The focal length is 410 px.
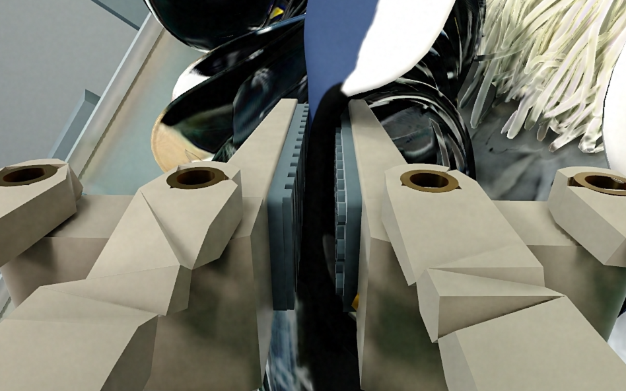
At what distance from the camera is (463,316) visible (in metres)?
0.027

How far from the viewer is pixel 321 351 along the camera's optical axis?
0.240m

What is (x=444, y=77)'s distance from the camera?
0.266 metres

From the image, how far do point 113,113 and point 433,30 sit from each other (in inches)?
24.05

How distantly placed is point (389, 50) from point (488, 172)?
25.7 cm

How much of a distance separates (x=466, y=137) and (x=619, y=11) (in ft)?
0.395

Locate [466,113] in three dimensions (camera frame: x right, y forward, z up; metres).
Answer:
(0.125, 0.335, 0.067)

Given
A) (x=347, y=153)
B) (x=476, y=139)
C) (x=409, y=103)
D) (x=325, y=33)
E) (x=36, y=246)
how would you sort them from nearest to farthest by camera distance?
(x=36, y=246)
(x=347, y=153)
(x=325, y=33)
(x=409, y=103)
(x=476, y=139)

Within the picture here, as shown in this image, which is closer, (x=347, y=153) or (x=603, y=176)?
(x=603, y=176)

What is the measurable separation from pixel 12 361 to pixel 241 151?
48 mm

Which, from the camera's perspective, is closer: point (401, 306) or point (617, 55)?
point (401, 306)

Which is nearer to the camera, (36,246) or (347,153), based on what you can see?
(36,246)

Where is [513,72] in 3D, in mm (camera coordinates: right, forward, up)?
(144, 295, 89)

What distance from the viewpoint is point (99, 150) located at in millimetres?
599

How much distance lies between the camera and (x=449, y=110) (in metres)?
0.245

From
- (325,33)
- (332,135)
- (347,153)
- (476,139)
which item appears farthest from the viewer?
(476,139)

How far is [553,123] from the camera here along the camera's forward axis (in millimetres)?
263

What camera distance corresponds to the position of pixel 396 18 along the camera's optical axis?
6.7 centimetres

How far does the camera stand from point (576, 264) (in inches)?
1.62

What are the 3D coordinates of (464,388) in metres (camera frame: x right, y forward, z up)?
(0.008, 0.022, -0.010)

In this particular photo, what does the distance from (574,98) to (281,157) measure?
0.262 metres

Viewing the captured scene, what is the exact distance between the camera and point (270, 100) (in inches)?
9.33

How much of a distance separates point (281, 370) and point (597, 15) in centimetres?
28.5
